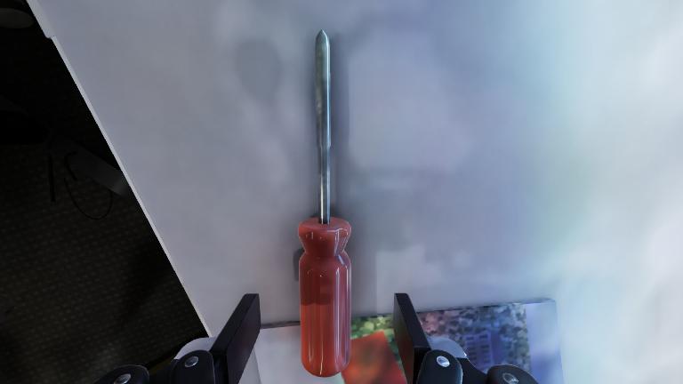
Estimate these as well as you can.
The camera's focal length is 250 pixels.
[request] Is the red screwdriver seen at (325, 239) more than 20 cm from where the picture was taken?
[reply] Nope
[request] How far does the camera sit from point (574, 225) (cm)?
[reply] Roughly 18.5 cm
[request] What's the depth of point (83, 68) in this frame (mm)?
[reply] Roughly 116 mm
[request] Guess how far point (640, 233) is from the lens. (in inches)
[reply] Roughly 7.8 in
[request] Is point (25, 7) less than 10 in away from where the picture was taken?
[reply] Nope
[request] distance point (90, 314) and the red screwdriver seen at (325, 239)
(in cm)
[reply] Roughly 125.3 cm
